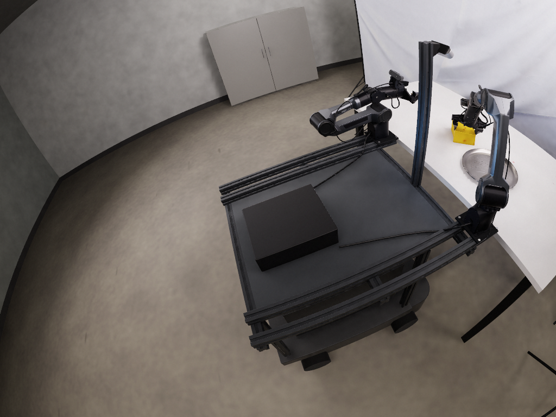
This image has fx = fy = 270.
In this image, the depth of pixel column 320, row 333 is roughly 108 centimetres.
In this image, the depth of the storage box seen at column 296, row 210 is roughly 86 centimetres.
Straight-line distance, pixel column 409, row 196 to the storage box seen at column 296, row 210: 41 centimetres.
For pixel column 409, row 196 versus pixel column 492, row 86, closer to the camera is pixel column 409, row 196.
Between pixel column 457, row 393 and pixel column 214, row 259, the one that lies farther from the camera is pixel column 214, row 259.
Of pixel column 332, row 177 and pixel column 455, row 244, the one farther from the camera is pixel column 455, row 244.
